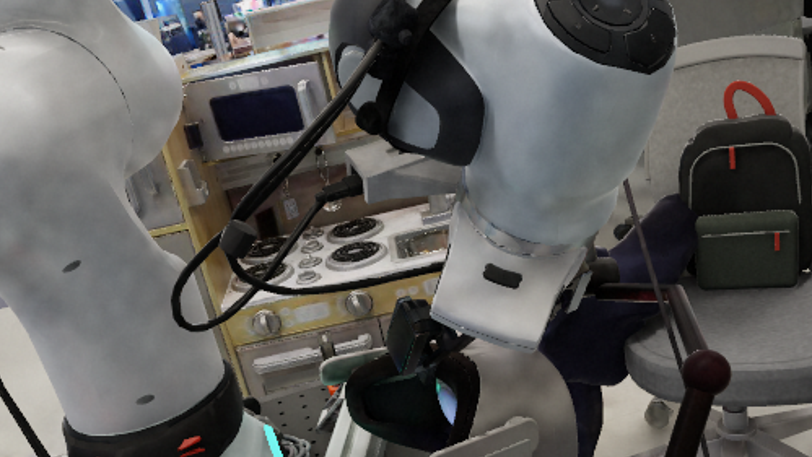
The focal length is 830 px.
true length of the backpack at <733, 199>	1.2 feet
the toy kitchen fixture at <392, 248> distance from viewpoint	5.8 feet
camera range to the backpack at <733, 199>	4.9 feet
